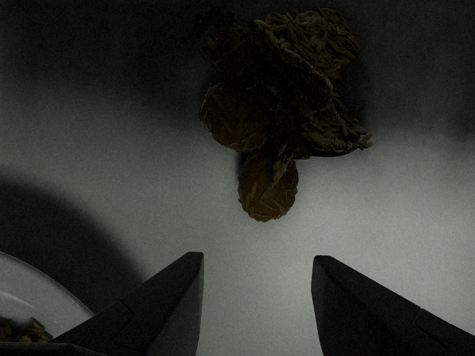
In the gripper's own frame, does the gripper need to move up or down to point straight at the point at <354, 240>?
down
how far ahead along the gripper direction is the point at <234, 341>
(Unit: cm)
6.0
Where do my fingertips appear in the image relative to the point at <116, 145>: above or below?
below
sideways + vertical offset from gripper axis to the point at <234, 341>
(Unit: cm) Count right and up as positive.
(-0.6, -6.7)
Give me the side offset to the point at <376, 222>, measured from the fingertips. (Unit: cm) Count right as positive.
4.9
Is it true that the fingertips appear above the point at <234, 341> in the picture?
yes
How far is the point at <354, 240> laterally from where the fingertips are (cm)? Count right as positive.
4.1
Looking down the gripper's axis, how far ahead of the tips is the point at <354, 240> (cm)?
5.4
